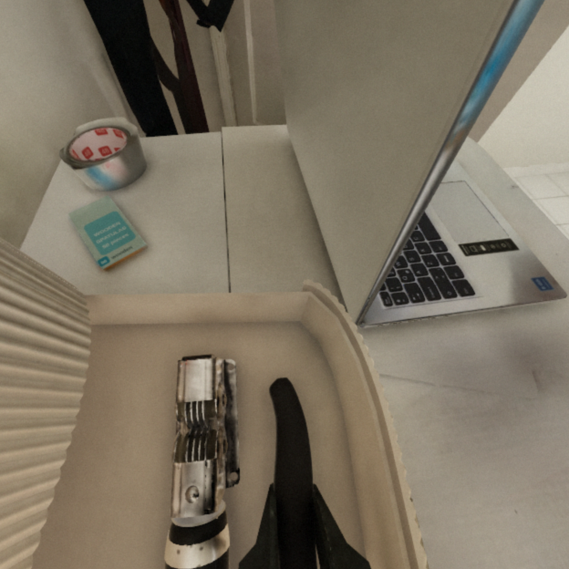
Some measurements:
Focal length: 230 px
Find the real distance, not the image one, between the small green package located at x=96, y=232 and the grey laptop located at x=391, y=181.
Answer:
34.0cm
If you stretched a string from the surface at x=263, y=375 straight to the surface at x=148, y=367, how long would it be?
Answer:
7.7cm
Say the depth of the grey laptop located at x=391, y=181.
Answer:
10.5cm
